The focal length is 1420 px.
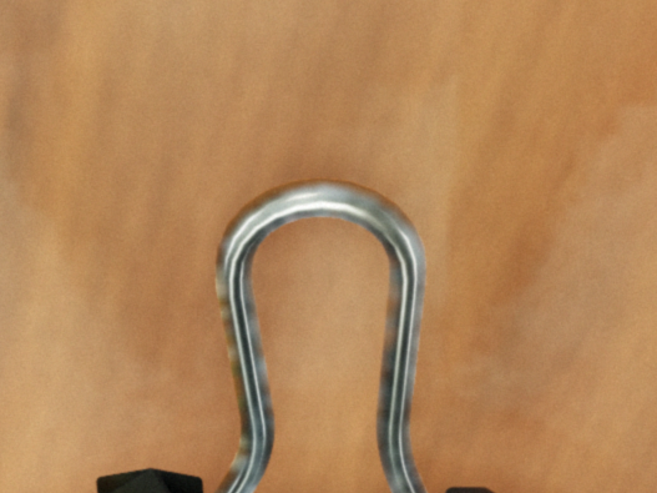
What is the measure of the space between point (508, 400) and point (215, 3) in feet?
0.16

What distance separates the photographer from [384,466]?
94 mm

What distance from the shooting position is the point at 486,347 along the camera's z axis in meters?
0.13

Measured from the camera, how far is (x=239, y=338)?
86mm

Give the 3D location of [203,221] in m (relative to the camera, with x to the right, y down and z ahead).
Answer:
(-0.011, -0.002, 0.121)

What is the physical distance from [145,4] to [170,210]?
0.76 inches

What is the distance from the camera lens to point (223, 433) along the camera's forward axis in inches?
5.36

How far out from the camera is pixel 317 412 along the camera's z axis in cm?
13.5

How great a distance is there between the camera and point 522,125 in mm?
116

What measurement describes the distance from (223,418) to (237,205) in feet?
0.08

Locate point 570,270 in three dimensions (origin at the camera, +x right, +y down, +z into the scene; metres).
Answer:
(0.021, 0.002, 0.125)

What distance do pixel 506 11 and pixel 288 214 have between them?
0.120ft

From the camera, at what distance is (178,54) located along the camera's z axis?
111 millimetres

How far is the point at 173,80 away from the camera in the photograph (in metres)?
0.11

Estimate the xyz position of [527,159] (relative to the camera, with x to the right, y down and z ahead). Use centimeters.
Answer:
(1.6, -0.7, 11.8)

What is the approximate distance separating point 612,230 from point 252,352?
4.6 cm

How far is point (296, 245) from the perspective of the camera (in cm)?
12.3

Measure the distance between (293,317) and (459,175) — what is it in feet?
0.07
